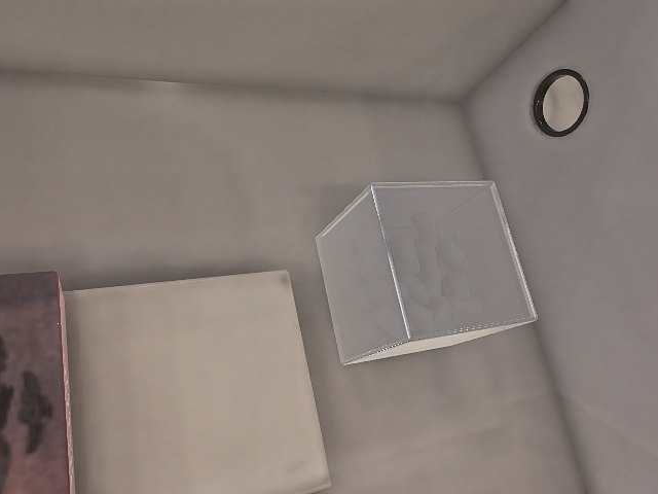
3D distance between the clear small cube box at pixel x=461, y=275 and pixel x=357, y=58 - 8.8cm
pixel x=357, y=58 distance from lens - 18.2cm
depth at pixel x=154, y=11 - 14.3cm
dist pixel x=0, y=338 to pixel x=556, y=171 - 17.2cm
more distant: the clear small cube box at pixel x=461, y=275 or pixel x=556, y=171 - pixel x=556, y=171
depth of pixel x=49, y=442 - 8.8cm
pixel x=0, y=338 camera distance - 9.0cm
